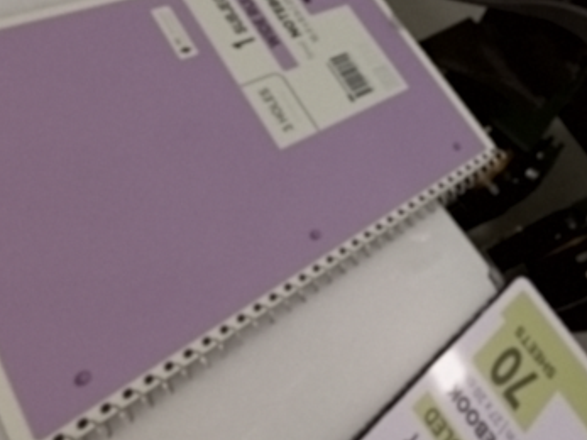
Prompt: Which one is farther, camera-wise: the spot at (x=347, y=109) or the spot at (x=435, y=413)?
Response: spot at (x=347, y=109)

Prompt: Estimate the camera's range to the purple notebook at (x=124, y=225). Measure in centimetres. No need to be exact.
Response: 24

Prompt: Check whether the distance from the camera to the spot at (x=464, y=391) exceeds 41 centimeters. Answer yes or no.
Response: No

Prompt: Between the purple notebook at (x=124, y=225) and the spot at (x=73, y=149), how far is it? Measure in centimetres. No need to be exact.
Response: 5

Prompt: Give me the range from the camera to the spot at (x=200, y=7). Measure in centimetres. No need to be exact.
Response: 27

